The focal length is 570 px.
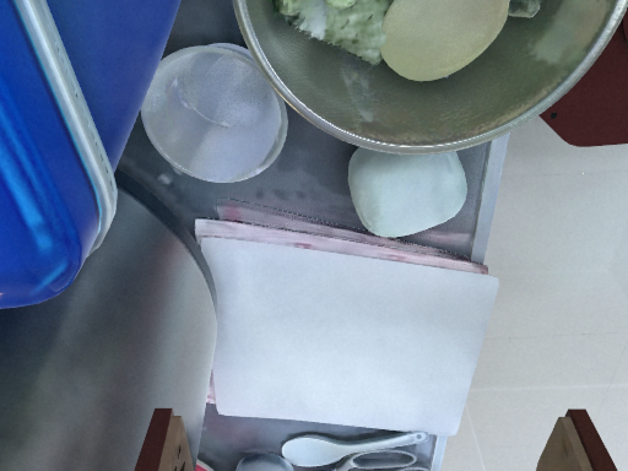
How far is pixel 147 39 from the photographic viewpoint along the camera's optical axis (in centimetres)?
25.6

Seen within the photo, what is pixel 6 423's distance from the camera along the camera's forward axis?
0.28m

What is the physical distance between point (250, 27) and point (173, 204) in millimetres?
217

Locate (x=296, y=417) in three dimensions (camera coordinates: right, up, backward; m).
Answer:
(-0.021, -0.212, -0.665)

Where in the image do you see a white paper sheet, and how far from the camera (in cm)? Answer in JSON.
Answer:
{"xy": [361, 352], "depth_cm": 58.6}

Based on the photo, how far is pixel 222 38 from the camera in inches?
16.22

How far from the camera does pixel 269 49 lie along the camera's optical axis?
34.1 cm

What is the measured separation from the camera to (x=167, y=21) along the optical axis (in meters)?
0.29

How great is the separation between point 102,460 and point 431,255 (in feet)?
1.02

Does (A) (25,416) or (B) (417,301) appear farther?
(B) (417,301)

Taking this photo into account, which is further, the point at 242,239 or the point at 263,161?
the point at 242,239

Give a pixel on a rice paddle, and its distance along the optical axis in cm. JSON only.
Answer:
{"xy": [320, 449], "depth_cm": 70.4}

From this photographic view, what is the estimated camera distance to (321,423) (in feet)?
2.23

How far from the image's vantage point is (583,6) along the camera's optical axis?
330 mm

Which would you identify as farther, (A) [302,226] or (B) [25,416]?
(A) [302,226]

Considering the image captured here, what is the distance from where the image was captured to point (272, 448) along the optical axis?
0.72 metres

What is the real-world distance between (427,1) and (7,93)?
27.3 centimetres

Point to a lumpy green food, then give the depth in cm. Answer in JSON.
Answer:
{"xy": [350, 28], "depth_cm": 36.3}

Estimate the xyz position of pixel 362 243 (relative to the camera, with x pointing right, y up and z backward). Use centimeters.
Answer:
(4.3, -0.7, -50.5)

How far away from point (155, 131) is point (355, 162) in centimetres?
14.6
